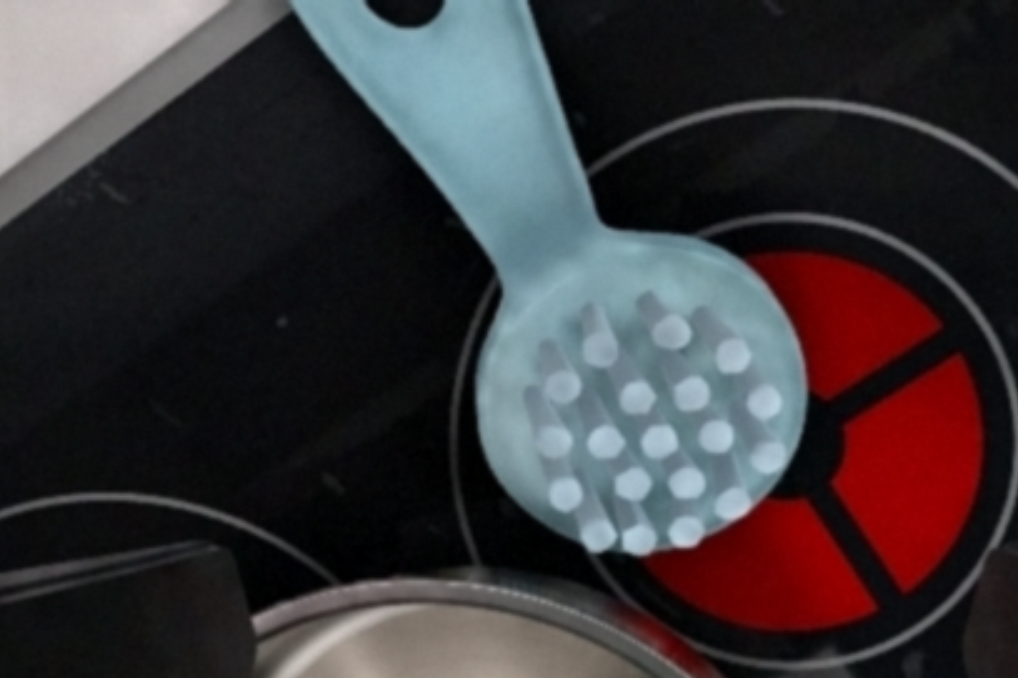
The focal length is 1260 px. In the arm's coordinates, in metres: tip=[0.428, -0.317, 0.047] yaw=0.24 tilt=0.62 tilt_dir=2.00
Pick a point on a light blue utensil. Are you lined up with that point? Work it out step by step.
Light blue utensil: pixel (609, 346)
Where the gripper would land, going straight down: (673, 479)
Error right in the image ~ -0.006 m
Error up in the image ~ 0.016 m
Image right, in the arm's axes = (cos(yaw), sin(yaw)) = (cos(0.24), sin(0.24)) = (0.971, 0.238)
Image up, in the arm's axes = (-sin(yaw), cos(yaw)) = (-0.238, 0.971)
Move = error right * image right + error up * image up = -0.006 * (0.971, 0.238) + 0.016 * (-0.238, 0.971) = (-0.010, 0.014) m
Target = tip + move = (0.428, -0.317) + (-0.010, 0.014) = (0.418, -0.303) m
Distance to move = sqrt((-0.010)**2 + 0.014**2) = 0.017 m
Lined up (within 0.02 m)? 0.017 < 0.02, so yes
